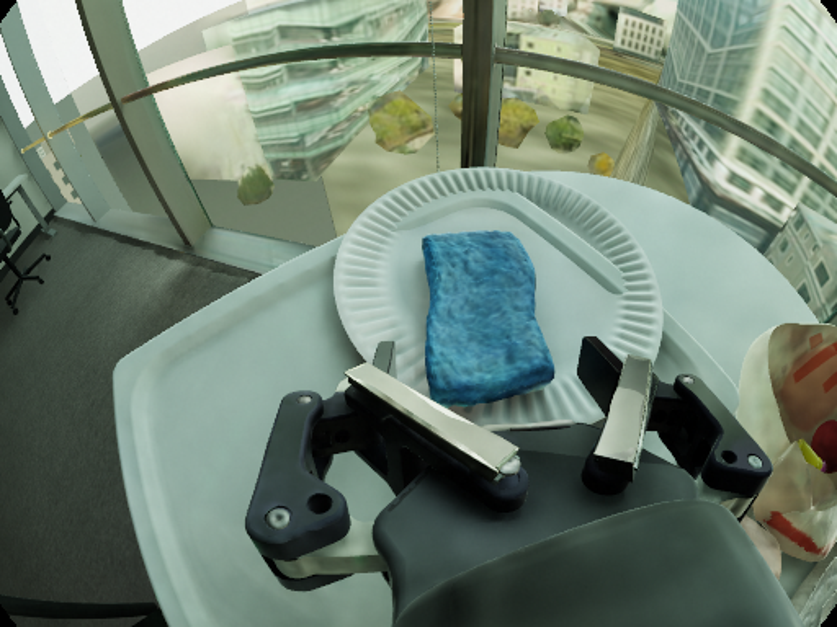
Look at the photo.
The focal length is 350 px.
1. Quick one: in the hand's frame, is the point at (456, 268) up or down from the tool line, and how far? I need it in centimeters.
Up by 2.7 centimeters.
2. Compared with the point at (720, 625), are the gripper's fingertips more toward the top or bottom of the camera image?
Top.
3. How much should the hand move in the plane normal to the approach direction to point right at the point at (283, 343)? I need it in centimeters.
Left by 11.5 centimeters, down by 1.3 centimeters.
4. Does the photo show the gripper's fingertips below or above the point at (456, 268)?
Below.
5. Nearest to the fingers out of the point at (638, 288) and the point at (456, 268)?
The point at (456, 268).
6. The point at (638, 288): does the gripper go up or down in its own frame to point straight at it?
Up.
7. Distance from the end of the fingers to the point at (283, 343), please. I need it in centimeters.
11.9 centimeters.
